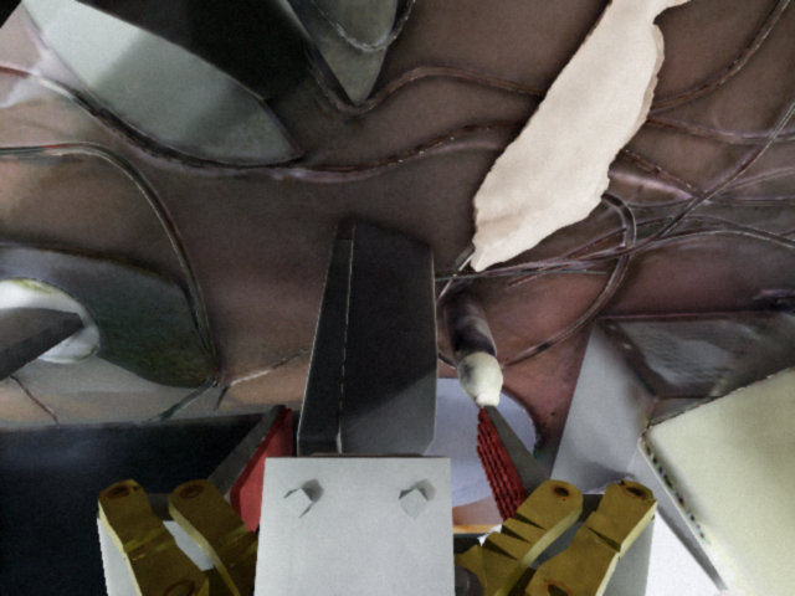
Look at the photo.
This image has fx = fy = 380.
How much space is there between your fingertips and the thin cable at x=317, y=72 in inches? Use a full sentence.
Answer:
The distance from the fingertips to the thin cable at x=317, y=72 is 8.1 inches.
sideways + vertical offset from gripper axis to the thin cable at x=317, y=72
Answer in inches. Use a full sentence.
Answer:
The sideways and vertical offset from the gripper's axis to the thin cable at x=317, y=72 is 1.7 inches to the left and 7.3 inches up.
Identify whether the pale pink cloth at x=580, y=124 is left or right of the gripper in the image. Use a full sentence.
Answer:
To grasp the pale pink cloth, the jaws have to slide right.
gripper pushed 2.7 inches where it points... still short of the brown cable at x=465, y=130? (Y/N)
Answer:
Y.
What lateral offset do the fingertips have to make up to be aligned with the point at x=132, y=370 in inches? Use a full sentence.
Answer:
With respect to the gripper tips, the lateral displacement of the point at x=132, y=370 is 10.0 inches to the left.
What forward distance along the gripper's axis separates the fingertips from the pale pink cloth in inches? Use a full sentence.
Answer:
Along where the gripper points, the separation between its tips and the pale pink cloth is 3.4 inches.
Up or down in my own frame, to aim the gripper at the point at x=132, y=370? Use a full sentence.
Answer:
In the gripper frame, pointing straight at the point at x=132, y=370 requires the gripper to move down.
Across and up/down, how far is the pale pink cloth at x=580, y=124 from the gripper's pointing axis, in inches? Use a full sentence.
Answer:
The alignment correction needed for the pale pink cloth at x=580, y=124 in the tool frame is 4.8 inches to the right and 6.1 inches up.
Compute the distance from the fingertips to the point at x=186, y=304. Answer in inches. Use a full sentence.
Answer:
The gap from the gripper tips to the point at x=186, y=304 is around 9.4 inches.
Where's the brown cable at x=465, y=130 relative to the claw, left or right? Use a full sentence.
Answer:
In the photo, the brown cable at x=465, y=130 is found to the right of the gripper.
